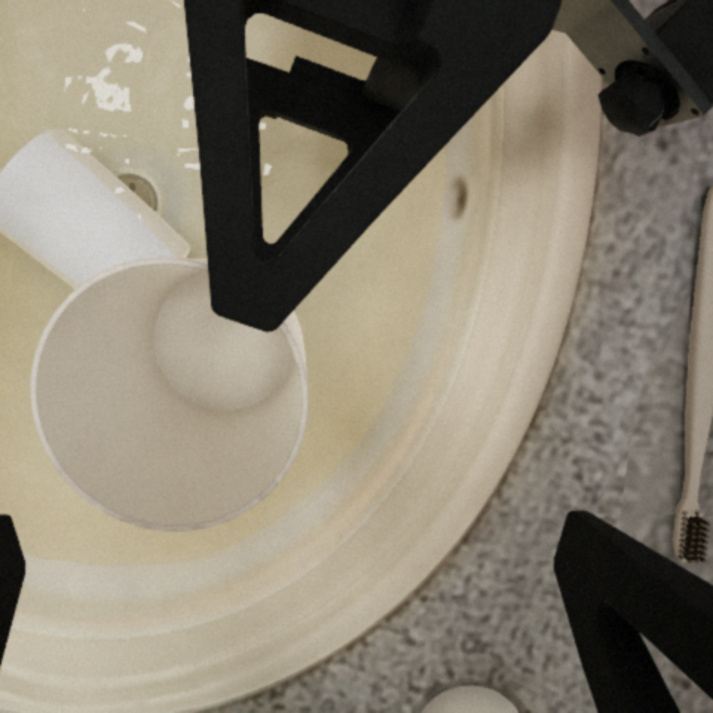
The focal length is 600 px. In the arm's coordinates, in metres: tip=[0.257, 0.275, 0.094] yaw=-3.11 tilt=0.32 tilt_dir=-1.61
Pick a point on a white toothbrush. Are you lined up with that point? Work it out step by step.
White toothbrush: pixel (701, 400)
Going straight down, the gripper lands at: (284, 473)
Gap right in the picture ~ 0.199 m
Gap up in the picture ~ -0.023 m (measured in the arm's xy plane; from this camera angle, the point appears above the landing spot)
Picture right, in the arm's axes = (cos(yaw), sin(yaw)) = (cos(-3.11), sin(-3.11)) = (-1.000, -0.032)
Picture up, in the arm's axes = (-sin(yaw), cos(yaw)) = (0.032, -1.000)
Move = gap right * picture right + gap up * picture up = 0.199 * (-1.000, -0.032) + (-0.023) * (0.032, -1.000) = (-0.200, 0.017) m
Target = tip + move = (0.257, 0.275) + (-0.200, 0.017) = (0.057, 0.292) m
Length of the move = sqrt((-0.200)**2 + 0.017**2) = 0.201 m
Lined up (within 0.02 m)? 0.201 >= 0.02, so no
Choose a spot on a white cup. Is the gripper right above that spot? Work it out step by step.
White cup: pixel (54, 181)
Going straight down, the gripper lands at: (284, 473)
Gap right in the picture ~ -0.109 m
Gap up in the picture ~ 0.083 m
Picture right, in the arm's axes = (cos(yaw), sin(yaw)) = (cos(-3.11), sin(-3.11)) = (-1.000, -0.032)
Picture up, in the arm's axes = (-sin(yaw), cos(yaw)) = (0.032, -1.000)
Move = gap right * picture right + gap up * picture up = -0.109 * (-1.000, -0.032) + 0.083 * (0.032, -1.000) = (0.112, -0.080) m
Target = tip + move = (0.257, 0.275) + (0.112, -0.080) = (0.369, 0.195) m
Length of the move = sqrt(0.112**2 + (-0.080)**2) = 0.138 m
Lined up (within 0.02 m)? 0.138 >= 0.02, so no
